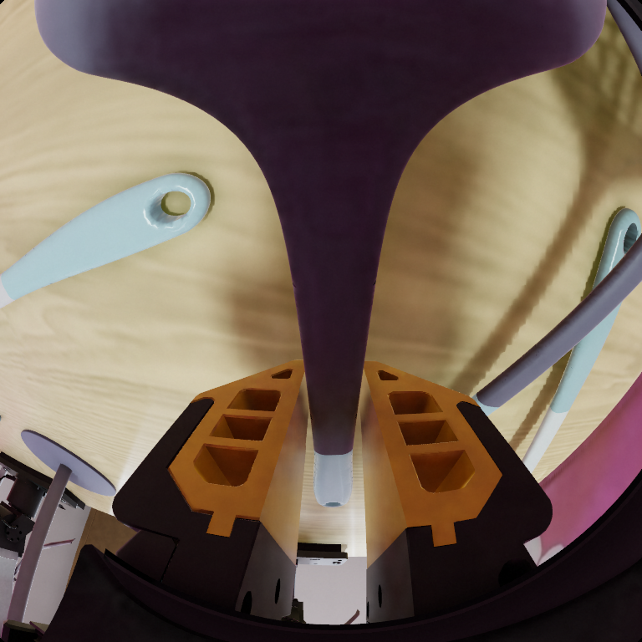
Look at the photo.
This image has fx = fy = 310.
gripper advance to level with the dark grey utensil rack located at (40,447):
1.7 cm
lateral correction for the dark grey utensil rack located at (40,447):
Left by 34.1 cm
